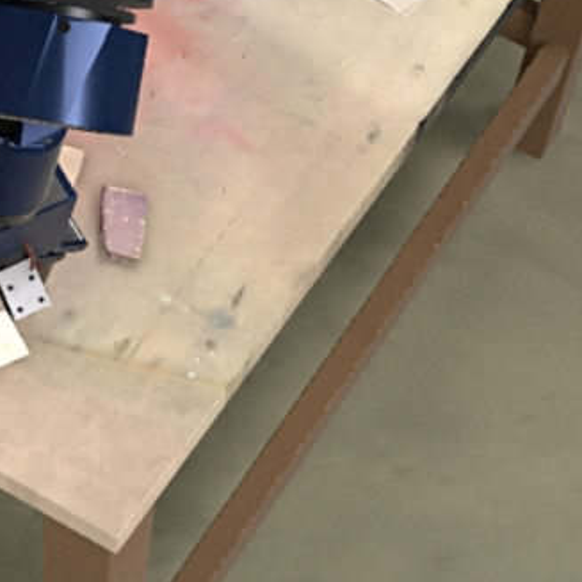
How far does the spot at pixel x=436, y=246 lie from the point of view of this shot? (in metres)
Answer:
About 2.36 m.
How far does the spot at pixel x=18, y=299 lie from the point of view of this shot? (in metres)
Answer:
About 1.25 m.
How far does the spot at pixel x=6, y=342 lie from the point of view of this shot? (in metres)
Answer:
About 1.43 m.
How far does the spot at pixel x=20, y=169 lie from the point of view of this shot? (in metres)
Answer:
About 1.11 m.
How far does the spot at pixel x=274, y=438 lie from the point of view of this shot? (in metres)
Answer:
About 2.16 m.
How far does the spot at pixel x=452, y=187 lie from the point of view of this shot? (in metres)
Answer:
About 2.42 m.
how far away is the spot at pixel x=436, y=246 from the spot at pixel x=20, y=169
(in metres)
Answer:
About 1.30 m.
